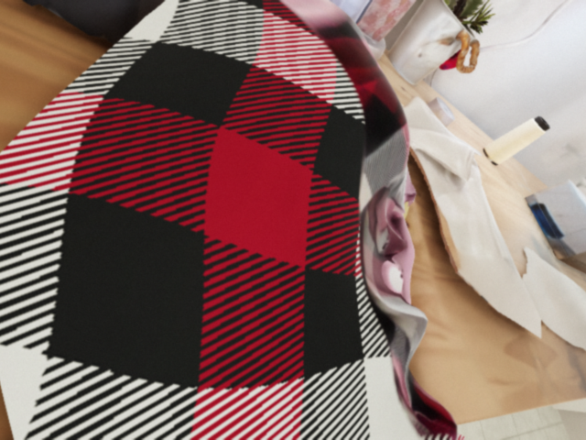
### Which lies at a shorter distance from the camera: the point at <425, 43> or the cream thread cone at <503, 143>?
point at <425, 43>

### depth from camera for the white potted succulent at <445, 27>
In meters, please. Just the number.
0.380

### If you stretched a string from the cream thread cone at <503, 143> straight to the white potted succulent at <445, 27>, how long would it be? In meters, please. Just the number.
0.297

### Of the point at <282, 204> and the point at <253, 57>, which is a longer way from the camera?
point at <253, 57>

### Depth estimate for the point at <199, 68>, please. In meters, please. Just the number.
0.108

